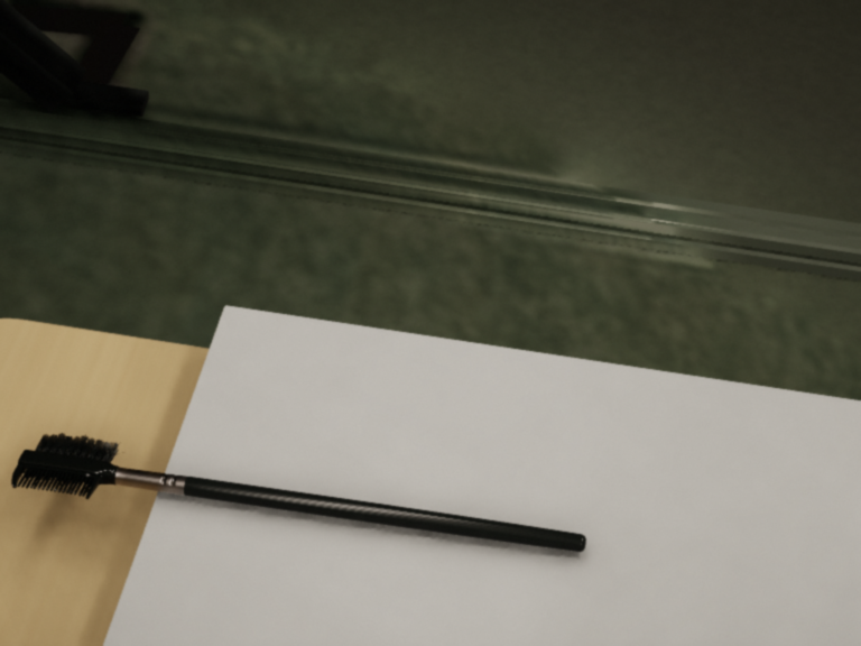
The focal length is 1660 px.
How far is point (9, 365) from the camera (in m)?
0.531
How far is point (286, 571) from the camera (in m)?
0.457
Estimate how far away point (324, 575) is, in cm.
45.6
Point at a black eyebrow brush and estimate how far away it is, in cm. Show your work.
Pixel: (86, 465)
Opposite edges: (19, 457), (586, 538)
Size in the image = sqrt((586 - 19)**2 + (538 - 457)**2) = 573 px
True size ~ 16.1 cm
Depth = focal length * true size / size in the image = 1660 * 16.1 / 573 = 46.6 cm
